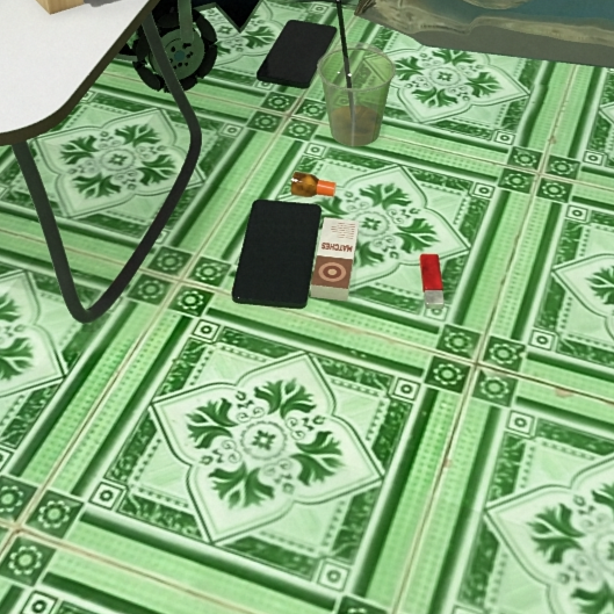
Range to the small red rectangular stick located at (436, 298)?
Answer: About 1.33 metres.
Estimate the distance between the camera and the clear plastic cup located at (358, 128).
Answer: About 1.55 metres.
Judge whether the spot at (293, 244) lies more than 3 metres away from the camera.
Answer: No.
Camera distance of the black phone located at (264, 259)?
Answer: About 1.38 metres.
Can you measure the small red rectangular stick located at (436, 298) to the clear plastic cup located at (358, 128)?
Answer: About 0.36 metres.
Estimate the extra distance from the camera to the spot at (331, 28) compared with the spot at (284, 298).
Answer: About 0.50 metres.
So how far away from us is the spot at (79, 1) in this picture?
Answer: About 1.17 metres.
